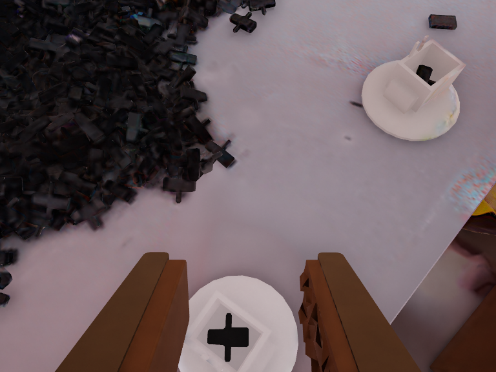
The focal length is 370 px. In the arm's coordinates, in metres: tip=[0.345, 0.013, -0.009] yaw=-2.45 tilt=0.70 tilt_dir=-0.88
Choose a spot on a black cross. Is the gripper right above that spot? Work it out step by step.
Black cross: at (245, 21)
Where the gripper would land: (245, 307)
Error right in the image ≈ -0.001 m
Error up in the image ≈ 0.105 m
Image right, in the arm's axes = (cos(yaw), sin(yaw)) = (cos(-2.45), sin(-2.45)) = (-0.770, -0.638)
Image up, in the arm's axes = (-sin(yaw), cos(yaw)) = (0.638, -0.770)
Move = error right × image right + error up × image up = -0.001 × (-0.770, -0.638) + 0.105 × (0.638, -0.770) = (0.068, -0.080) m
New position = tip + move = (0.345, 0.013) + (0.068, -0.080) = (0.413, -0.067) m
Length of the move = √(0.068² + (-0.080)²) = 0.105 m
Lined up (within 0.02 m)? 0.105 ≥ 0.02, so no
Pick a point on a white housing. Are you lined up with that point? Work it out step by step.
White housing: at (401, 96)
Where the gripper would land: (245, 307)
Error right in the image ≈ 0.049 m
Error up in the image ≈ 0.064 m
Image right, in the arm's axes = (cos(yaw), sin(yaw)) = (cos(-2.45), sin(-2.45)) = (-0.770, -0.638)
Image up, in the arm's axes = (-sin(yaw), cos(yaw)) = (0.638, -0.770)
Move = error right × image right + error up × image up = 0.049 × (-0.770, -0.638) + 0.064 × (0.638, -0.770) = (0.003, -0.081) m
New position = tip + move = (0.345, 0.013) + (0.003, -0.081) = (0.348, -0.068) m
Length of the move = √(0.003² + (-0.081)²) = 0.081 m
Lined up (within 0.02 m)? 0.081 ≥ 0.02, so no
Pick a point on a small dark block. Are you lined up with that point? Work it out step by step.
Small dark block: at (447, 22)
Where the gripper would land: (245, 307)
Error right in the image ≈ 0.077 m
Error up in the image ≈ 0.105 m
Image right, in the arm's axes = (cos(yaw), sin(yaw)) = (cos(-2.45), sin(-2.45)) = (-0.770, -0.638)
Image up, in the arm's axes = (-sin(yaw), cos(yaw)) = (0.638, -0.770)
Move = error right × image right + error up × image up = 0.077 × (-0.770, -0.638) + 0.105 × (0.638, -0.770) = (0.008, -0.130) m
New position = tip + move = (0.345, 0.013) + (0.008, -0.130) = (0.353, -0.117) m
Length of the move = √(0.008² + (-0.130)²) = 0.130 m
Lined up (within 0.02 m)? 0.130 ≥ 0.02, so no
